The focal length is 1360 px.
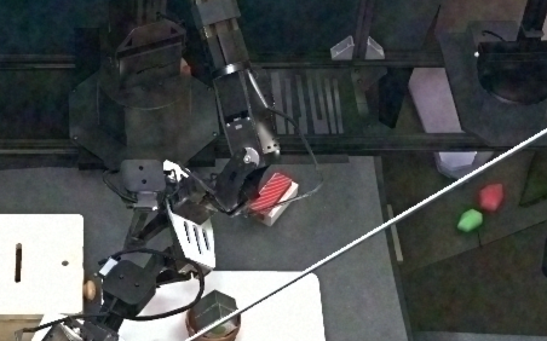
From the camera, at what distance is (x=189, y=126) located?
73.54 inches

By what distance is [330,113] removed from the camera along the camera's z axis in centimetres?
195.9

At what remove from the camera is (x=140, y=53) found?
1.765 meters

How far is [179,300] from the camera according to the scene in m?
1.699

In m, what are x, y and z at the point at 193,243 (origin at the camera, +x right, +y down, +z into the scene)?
(-0.091, 0.083, 1.545)

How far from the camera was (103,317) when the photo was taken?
1.456 m

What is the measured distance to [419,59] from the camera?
202.8cm

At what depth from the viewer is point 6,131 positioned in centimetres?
187.9

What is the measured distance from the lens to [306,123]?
194.0 centimetres

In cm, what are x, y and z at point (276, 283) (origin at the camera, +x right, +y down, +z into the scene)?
(0.4, 14.4, 173.1)

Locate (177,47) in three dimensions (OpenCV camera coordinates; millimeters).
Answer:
(-126, -160, 1788)

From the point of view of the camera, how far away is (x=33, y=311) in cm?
153.8
